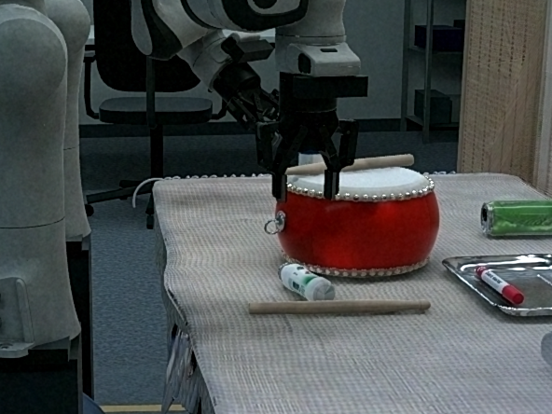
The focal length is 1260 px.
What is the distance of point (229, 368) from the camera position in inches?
55.36

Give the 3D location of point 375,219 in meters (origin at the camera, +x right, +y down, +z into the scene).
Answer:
(0.136, 0.017, 1.740)

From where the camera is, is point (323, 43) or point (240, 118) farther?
point (240, 118)

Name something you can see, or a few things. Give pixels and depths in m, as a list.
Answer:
- wooden drumstick [302,310]: 1.598 m
- red drum [366,209]: 1.740 m
- green can [527,211]: 2.015 m

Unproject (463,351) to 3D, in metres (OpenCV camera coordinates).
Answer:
(0.219, 0.169, 1.481)

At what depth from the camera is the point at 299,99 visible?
1.579 m

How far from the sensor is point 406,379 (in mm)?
1387

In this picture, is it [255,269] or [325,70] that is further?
[255,269]

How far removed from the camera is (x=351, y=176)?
1829 millimetres

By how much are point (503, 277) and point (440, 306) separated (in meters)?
0.176

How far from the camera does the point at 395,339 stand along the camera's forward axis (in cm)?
151.9

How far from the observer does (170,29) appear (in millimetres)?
2108

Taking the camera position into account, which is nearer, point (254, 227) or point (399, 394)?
point (399, 394)

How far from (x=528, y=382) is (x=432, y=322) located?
0.218 m

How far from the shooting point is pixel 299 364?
142.6 cm

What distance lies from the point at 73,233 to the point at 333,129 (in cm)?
51.1

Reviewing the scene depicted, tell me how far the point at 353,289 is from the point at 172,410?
1.627 m

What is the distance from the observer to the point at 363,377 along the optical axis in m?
1.389
